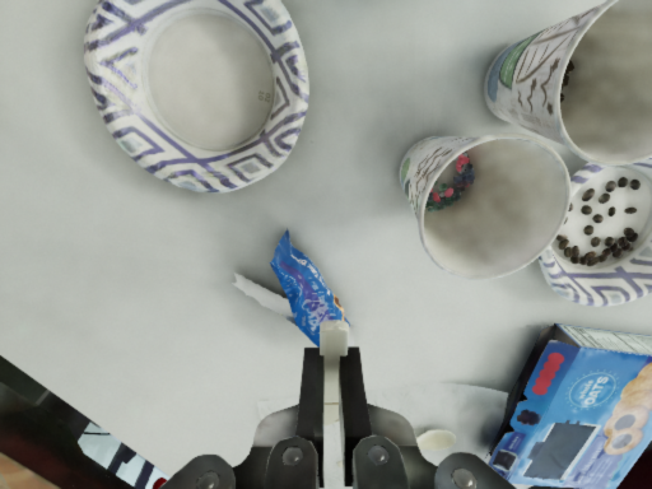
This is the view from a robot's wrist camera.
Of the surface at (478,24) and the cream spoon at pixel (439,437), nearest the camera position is the surface at (478,24).
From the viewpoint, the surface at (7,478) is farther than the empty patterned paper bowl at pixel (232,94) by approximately 0.197 metres.
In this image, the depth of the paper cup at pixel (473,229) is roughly 0.273 metres.
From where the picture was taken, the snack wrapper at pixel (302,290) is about 0.308 metres away.
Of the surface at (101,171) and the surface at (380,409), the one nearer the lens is the surface at (380,409).
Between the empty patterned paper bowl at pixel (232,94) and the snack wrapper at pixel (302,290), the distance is 0.167 metres.
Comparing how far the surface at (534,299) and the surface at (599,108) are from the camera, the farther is the surface at (534,299).
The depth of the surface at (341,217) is 0.328 metres.
